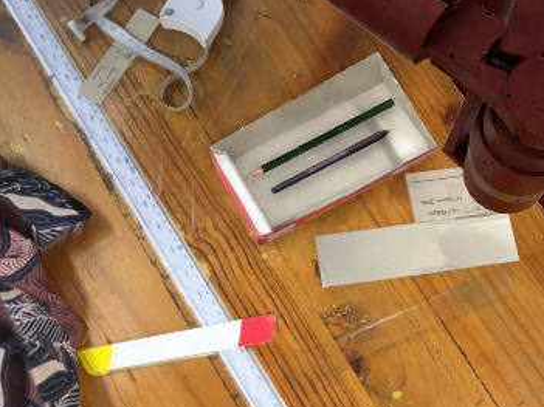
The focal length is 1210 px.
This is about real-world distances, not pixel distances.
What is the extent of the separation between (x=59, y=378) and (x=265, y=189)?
0.260 metres

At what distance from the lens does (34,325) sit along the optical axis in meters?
1.023

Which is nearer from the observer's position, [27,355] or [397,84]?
[27,355]

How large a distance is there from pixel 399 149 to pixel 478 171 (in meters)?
0.255

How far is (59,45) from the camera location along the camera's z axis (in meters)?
1.188

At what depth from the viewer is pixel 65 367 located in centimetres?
103.0

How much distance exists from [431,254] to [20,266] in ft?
1.206

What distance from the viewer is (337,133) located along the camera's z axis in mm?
1144

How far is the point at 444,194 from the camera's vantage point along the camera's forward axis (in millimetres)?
1128

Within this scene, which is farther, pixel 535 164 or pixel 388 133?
pixel 388 133

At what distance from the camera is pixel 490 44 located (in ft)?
2.713

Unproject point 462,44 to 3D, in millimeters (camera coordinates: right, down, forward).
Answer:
(129, -108, 826)

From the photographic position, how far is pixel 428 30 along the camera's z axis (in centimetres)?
81.4

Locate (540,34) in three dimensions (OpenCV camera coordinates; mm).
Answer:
(436, -274, 1988)

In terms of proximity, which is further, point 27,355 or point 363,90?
point 363,90

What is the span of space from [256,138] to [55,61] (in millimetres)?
213

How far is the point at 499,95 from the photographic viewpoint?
814 millimetres

